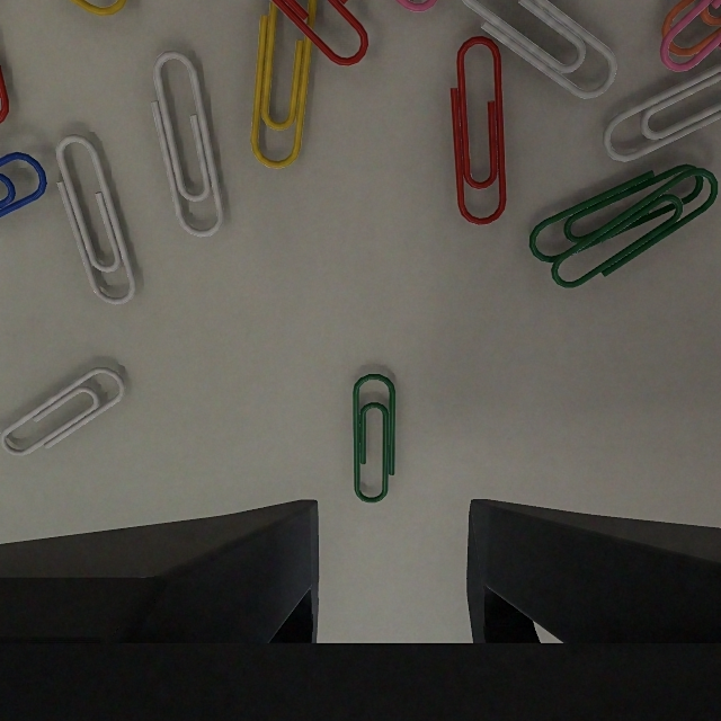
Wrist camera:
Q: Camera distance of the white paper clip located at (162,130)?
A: 11.7 centimeters
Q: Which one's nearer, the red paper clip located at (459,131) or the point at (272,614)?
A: The point at (272,614)
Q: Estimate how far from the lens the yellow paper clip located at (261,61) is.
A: 11.2 centimeters
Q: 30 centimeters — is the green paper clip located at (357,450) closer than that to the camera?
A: Yep
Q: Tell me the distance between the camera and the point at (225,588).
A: 4.9 centimeters
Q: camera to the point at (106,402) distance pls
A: 13.9 centimeters
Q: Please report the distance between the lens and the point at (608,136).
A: 11.7 centimeters
